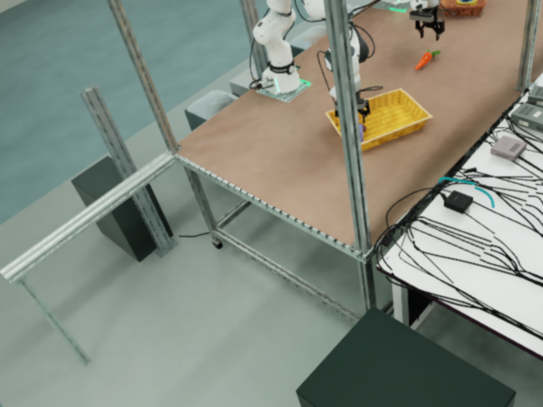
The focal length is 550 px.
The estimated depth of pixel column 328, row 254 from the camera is 296cm.
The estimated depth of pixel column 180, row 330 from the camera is 279cm.
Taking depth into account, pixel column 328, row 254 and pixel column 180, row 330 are 87cm apart.
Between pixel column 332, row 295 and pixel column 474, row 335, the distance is 69cm.
